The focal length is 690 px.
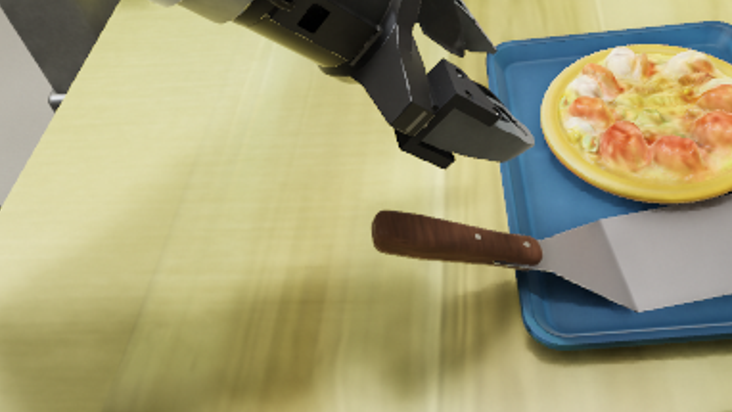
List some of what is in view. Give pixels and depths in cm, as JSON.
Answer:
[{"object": "silver spatula", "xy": [596, 259], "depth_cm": 43.9}, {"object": "pizza", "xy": [696, 106], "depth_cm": 50.0}]

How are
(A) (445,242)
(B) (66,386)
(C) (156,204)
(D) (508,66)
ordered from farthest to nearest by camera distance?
(D) (508,66), (C) (156,204), (B) (66,386), (A) (445,242)

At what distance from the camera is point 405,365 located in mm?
425

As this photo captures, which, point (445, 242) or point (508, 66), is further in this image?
point (508, 66)

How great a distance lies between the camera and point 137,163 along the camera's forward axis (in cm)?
58.5

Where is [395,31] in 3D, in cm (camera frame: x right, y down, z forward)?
(1.4, -7.6, 30.4)

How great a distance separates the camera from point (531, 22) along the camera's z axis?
632 mm

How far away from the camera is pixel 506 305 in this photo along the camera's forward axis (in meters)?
0.440

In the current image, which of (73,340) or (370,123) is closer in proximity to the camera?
(73,340)

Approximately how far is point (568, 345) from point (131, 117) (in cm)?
42.8

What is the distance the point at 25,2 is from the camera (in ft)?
2.482

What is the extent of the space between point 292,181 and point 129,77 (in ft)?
0.745

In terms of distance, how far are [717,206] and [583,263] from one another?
0.110 m

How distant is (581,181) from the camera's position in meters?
0.494

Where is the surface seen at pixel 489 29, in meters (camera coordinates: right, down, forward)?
(0.115, -0.163, 0.634)

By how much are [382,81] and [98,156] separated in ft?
1.228

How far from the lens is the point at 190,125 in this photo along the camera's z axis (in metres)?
0.607

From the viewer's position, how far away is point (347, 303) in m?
0.461
